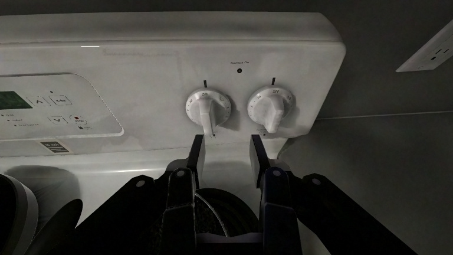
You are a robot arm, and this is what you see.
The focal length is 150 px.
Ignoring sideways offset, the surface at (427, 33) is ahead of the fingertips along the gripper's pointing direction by 15.9 centimetres.
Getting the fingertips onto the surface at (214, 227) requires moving 2.2 centimetres to the left, 22.1 centimetres down and 4.1 centimetres forward.
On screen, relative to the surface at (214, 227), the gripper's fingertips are higher.
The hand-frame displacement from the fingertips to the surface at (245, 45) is 1.6 centimetres to the right, 7.0 centimetres up and 5.4 centimetres forward.
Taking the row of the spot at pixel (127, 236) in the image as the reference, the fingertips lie above it.
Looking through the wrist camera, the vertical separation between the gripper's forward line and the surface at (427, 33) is 8.2 centimetres up.
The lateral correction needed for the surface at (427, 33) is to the right.
